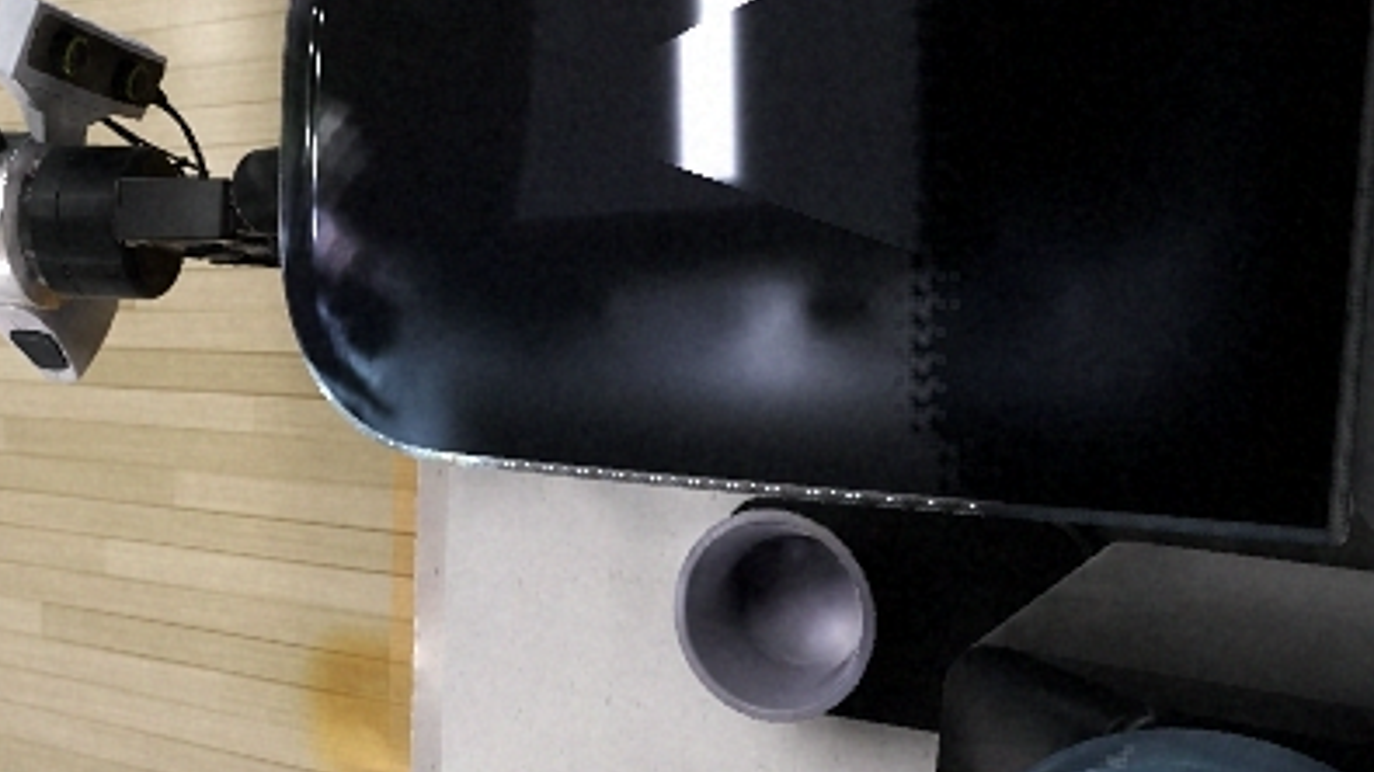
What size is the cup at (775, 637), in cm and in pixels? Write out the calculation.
Real size ≈ 8.4 cm
Endpoints: (775, 512), (775, 722)
Apparent size = 722 − 512 = 210 px
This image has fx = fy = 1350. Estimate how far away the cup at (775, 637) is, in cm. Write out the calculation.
Distance from the camera = focal length × real size ÷ apparent size = 1350 × 8.4 ÷ 210 = 54.0 cm
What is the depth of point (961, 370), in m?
0.260
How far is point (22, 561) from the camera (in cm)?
213.4
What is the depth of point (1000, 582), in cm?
53.4
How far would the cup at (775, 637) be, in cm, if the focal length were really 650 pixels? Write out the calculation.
Distance from the camera = focal length × real size ÷ apparent size = 650 × 8.4 ÷ 210 = 26.0 cm
